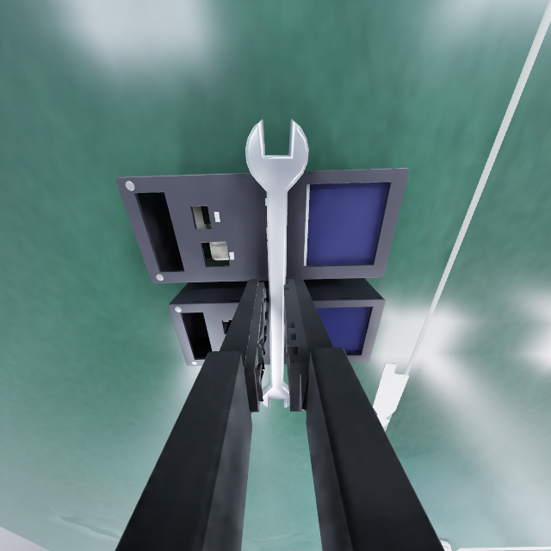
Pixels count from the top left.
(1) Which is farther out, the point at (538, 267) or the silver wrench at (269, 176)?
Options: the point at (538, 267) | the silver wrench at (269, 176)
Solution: the point at (538, 267)
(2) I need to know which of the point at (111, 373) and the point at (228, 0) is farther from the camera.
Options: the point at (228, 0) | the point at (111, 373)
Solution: the point at (111, 373)
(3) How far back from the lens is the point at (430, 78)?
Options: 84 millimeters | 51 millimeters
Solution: 84 millimeters
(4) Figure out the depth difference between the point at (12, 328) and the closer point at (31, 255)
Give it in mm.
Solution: 26 millimeters
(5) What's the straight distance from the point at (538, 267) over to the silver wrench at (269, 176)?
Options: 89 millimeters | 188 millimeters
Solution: 188 millimeters
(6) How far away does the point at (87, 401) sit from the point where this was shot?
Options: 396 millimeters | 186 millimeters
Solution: 186 millimeters
